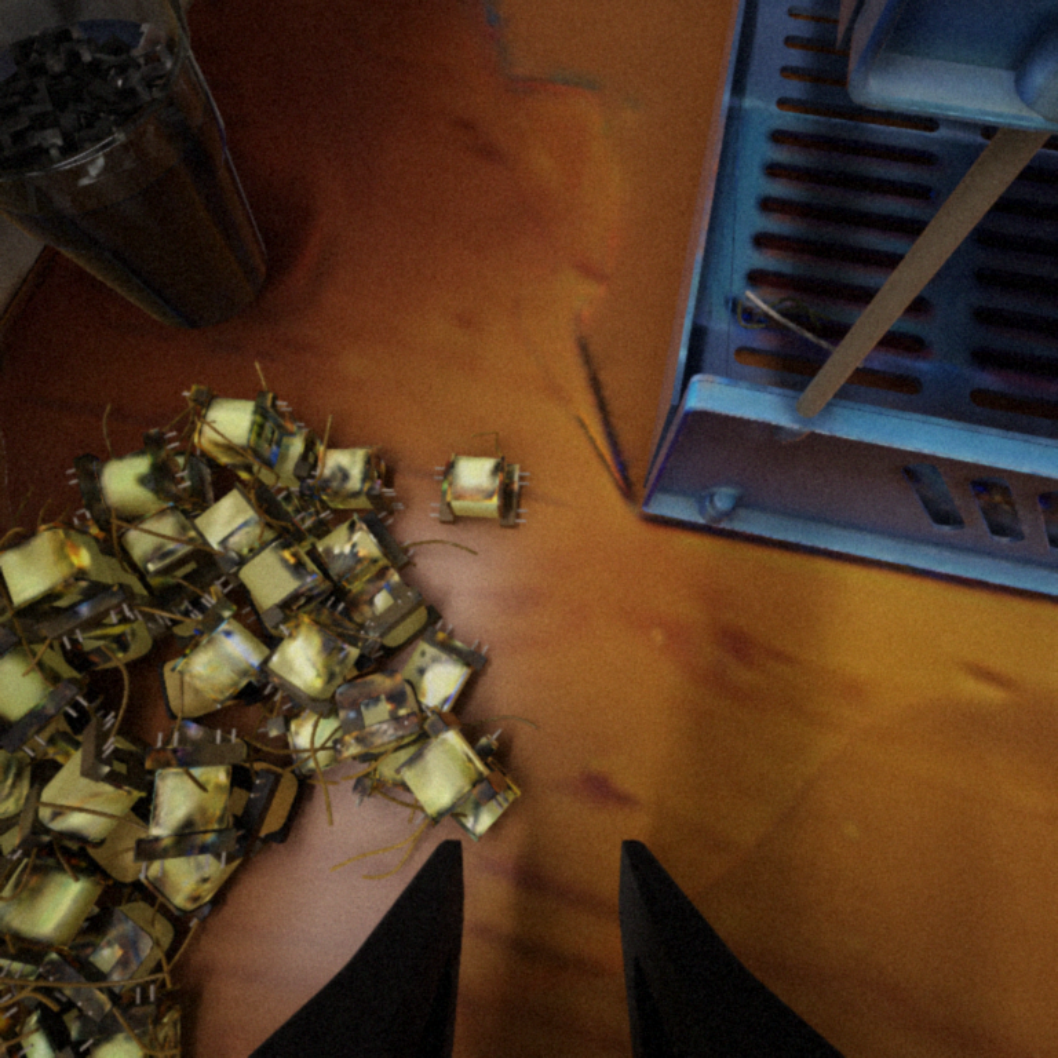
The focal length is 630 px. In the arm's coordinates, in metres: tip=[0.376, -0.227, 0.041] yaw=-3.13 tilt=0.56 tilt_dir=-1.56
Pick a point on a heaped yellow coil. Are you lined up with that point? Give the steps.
Heaped yellow coil: at (194, 830)
Where the gripper would land: (540, 817)
Error right in the picture ~ -0.066 m
Error up in the picture ~ 0.003 m
Picture right, in the arm's axes = (cos(yaw), sin(yaw)) = (cos(-3.13), sin(-3.13)) = (-1.000, -0.012)
Picture up, in the arm's axes = (-sin(yaw), cos(yaw)) = (0.012, -1.000)
Move = error right * picture right + error up * picture up = -0.066 * (-1.000, -0.012) + 0.003 * (0.012, -1.000) = (0.066, -0.002) m
Goal = tip + move = (0.376, -0.227) + (0.066, -0.002) = (0.442, -0.229) m
Distance to move = sqrt(0.066**2 + (-0.002)**2) = 0.066 m
Lined up (within 0.02 m)? 0.066 >= 0.02, so no
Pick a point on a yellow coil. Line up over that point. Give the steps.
Yellow coil: at (469, 485)
Where the gripper would land: (540, 817)
Error right in the picture ~ -0.017 m
Error up in the picture ~ 0.077 m
Picture right, in the arm's axes = (cos(yaw), sin(yaw)) = (cos(-3.13), sin(-3.13)) = (-1.000, -0.012)
Picture up, in the arm's axes = (-sin(yaw), cos(yaw)) = (0.012, -1.000)
Move = error right * picture right + error up * picture up = -0.017 * (-1.000, -0.012) + 0.077 * (0.012, -1.000) = (0.018, -0.077) m
Goal = tip + move = (0.376, -0.227) + (0.018, -0.077) = (0.394, -0.304) m
Distance to move = sqrt(0.018**2 + (-0.077)**2) = 0.079 m
Lined up to begin with (within 0.02 m)? 0.079 >= 0.02, so no
